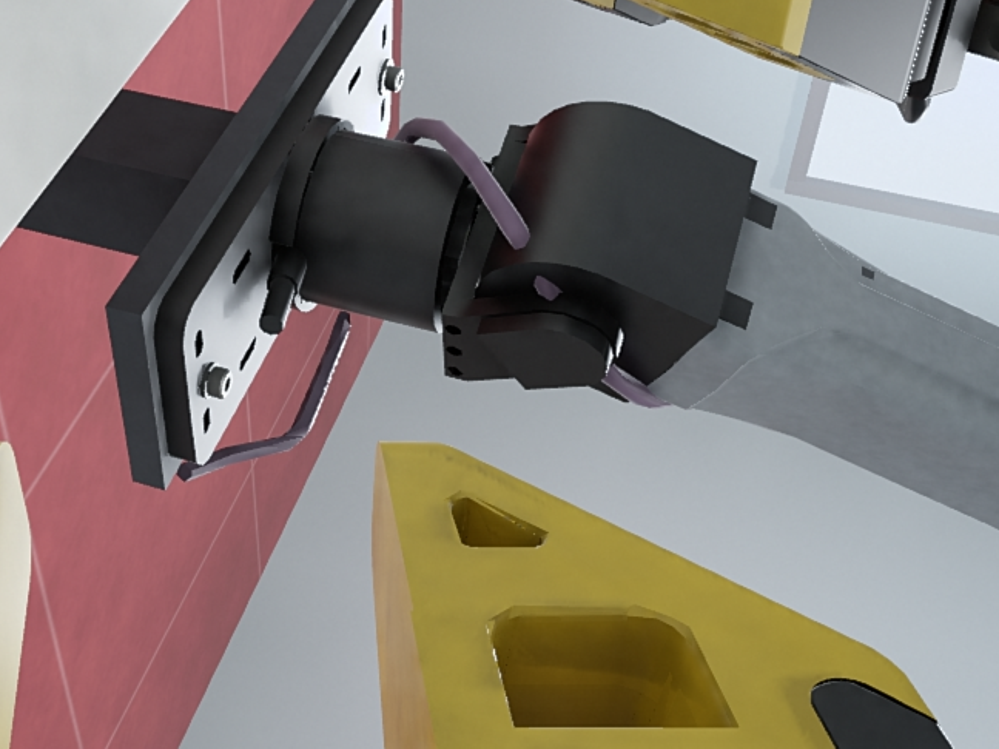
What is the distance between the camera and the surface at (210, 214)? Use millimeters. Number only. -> 471
